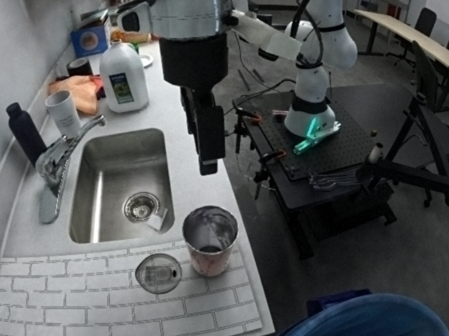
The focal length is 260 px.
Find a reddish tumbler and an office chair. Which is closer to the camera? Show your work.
Reddish tumbler: pixel (205, 225), depth ~ 45.1 cm
Office chair: pixel (428, 72), depth ~ 105.4 cm
Compare the depths: 45.1 < 105.4
Closer: reddish tumbler
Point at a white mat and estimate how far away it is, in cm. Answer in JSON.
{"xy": [68, 314], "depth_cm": 40.6}
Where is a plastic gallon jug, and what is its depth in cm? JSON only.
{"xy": [116, 84], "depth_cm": 80.2}
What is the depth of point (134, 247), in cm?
52.5
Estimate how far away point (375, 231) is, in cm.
131.8
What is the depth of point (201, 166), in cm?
30.9
